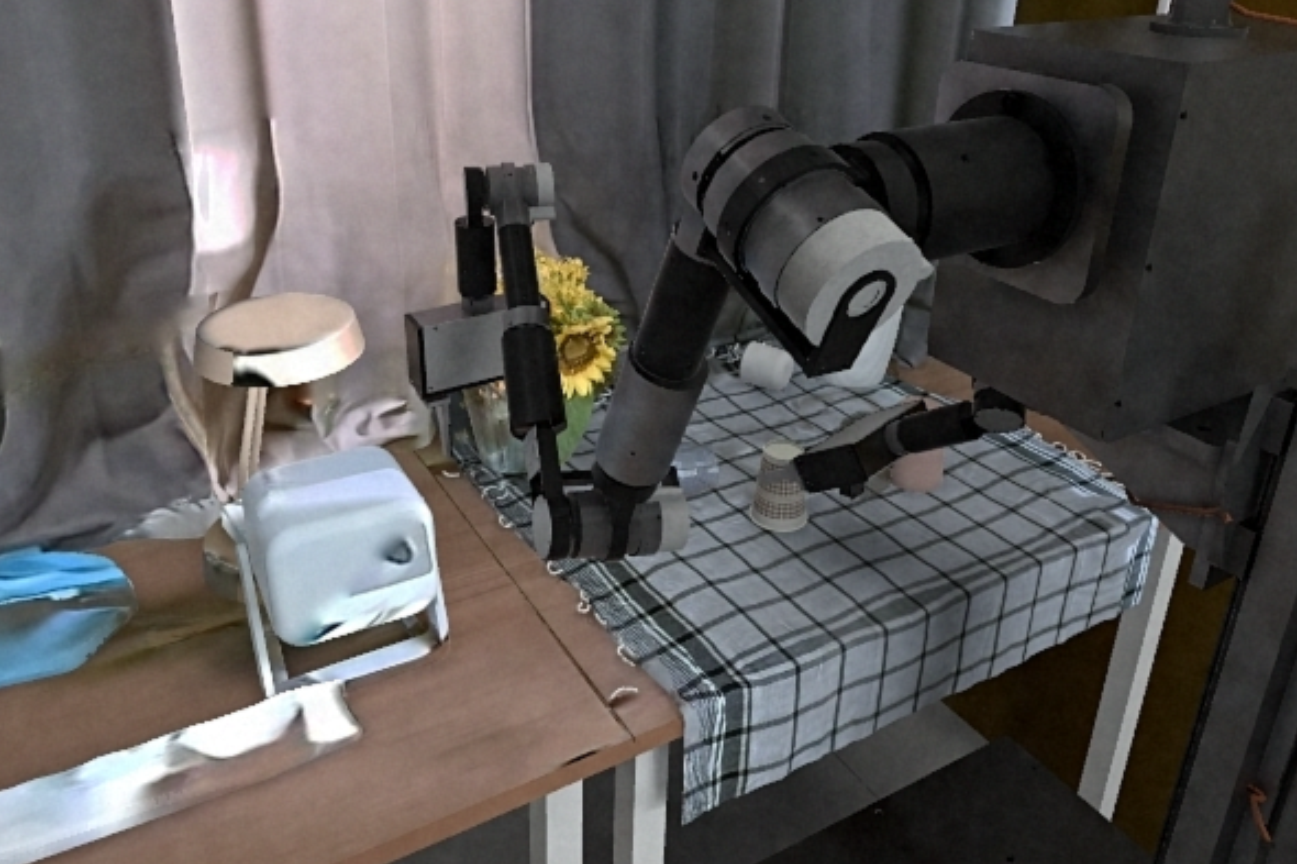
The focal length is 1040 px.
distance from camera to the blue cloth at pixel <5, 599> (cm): 112.1
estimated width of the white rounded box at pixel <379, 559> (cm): 18.2
